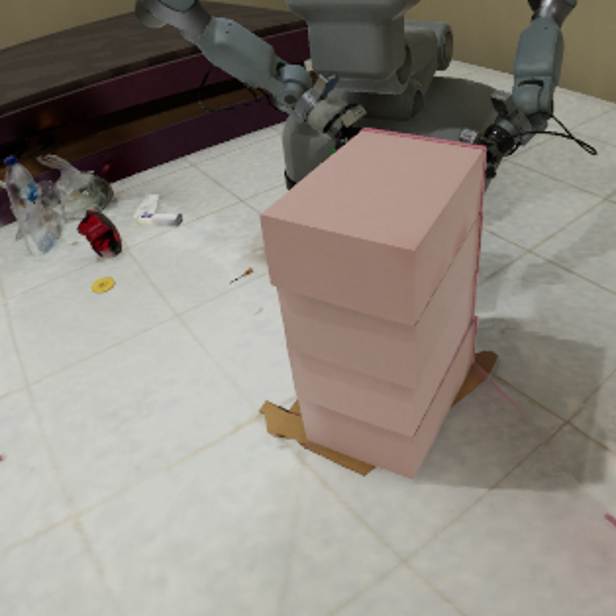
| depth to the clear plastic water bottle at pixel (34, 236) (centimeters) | 160.3 |
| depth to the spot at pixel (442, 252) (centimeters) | 71.8 |
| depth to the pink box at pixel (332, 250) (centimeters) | 67.3 |
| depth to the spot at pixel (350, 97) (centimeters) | 145.6 |
